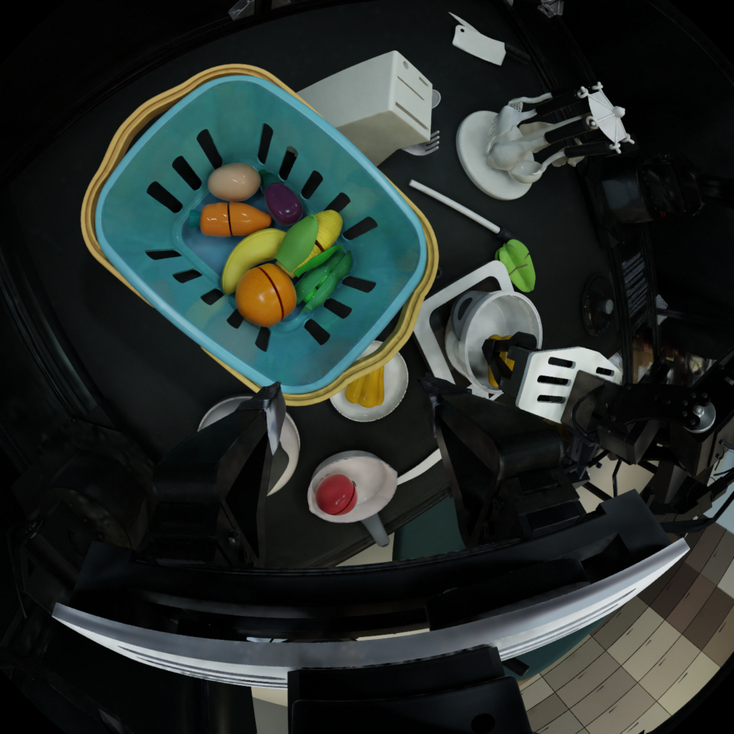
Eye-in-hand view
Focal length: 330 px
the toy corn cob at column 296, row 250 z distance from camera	27.6 cm
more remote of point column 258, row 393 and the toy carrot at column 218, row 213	the toy carrot at column 218, row 213
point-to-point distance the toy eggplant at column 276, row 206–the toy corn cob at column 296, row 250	5.9 cm
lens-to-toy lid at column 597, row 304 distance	47.5 cm
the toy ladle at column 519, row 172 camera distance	34.7 cm
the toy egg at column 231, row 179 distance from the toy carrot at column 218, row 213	3.4 cm
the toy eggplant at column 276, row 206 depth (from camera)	28.5 cm
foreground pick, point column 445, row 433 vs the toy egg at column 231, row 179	point column 445, row 433
